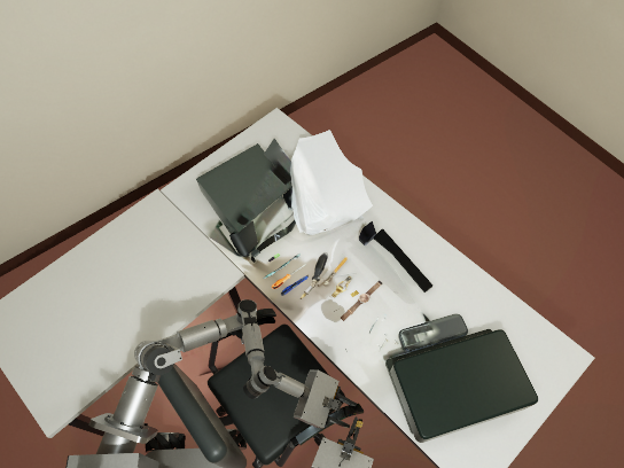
Operator: closest to cam between the point at <490, 376> and the white plastic bag at pixel <332, 186>?
Robot: the point at <490, 376>
Operator: What's the depth to the point at <240, 424>? Round it.
Robot: 1.9 metres
Operator: If you measured straight from the large dark box at pixel <482, 394> to the dark grey electronic gadget at pixel <427, 329> with a ruler, what would you get? Round it.
Robot: 0.3 metres
Operator: Looking at this photo, what's the depth of the dark grey electronic gadget at pixel <427, 329>? Round it.
Robot: 1.8 metres
Operator: Distance of the large dark box at pixel <482, 394> from the lens? Round it.
Robot: 1.6 metres
